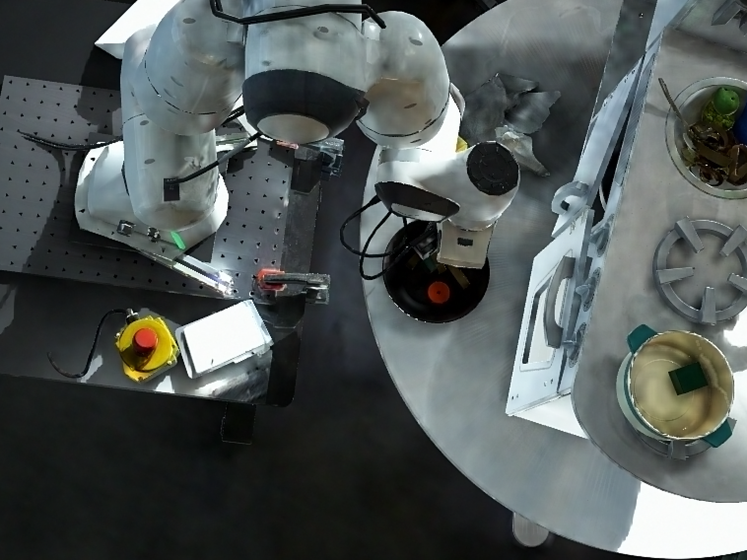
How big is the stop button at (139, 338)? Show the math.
Actual span ≈ 10.0 cm
Edges: (126, 313), (159, 374)
Span in pixels = √((159 - 126)² + (374 - 313)²) = 69 px
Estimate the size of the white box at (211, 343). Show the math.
Actual span ≈ 12.8 cm
Edges: (182, 356), (263, 323)
Span in pixels = √((263 - 182)² + (356 - 323)²) = 87 px
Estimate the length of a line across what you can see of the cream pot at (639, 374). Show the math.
Actual span ≈ 13.2 cm
Edges: (616, 377), (734, 393)
Span in pixels = √((734 - 616)² + (393 - 377)²) = 119 px
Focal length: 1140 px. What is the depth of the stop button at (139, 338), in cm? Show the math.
Depth = focal length · actual span / span in pixels = 1140 · 10.0 / 69 = 165.2 cm
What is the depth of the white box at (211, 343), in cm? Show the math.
Depth = focal length · actual span / span in pixels = 1140 · 12.8 / 87 = 167.7 cm
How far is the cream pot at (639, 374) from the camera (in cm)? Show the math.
Depth = focal length · actual span / span in pixels = 1140 · 13.2 / 119 = 126.5 cm
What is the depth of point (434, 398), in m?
1.801
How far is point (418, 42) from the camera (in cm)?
110.9
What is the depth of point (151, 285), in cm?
168.3
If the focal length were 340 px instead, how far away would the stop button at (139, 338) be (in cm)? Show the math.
Depth = focal length · actual span / span in pixels = 340 · 10.0 / 69 = 49.3 cm
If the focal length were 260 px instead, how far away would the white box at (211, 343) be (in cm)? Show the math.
Depth = focal length · actual span / span in pixels = 260 · 12.8 / 87 = 38.3 cm
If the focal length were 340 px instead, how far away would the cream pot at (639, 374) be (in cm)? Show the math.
Depth = focal length · actual span / span in pixels = 340 · 13.2 / 119 = 37.7 cm
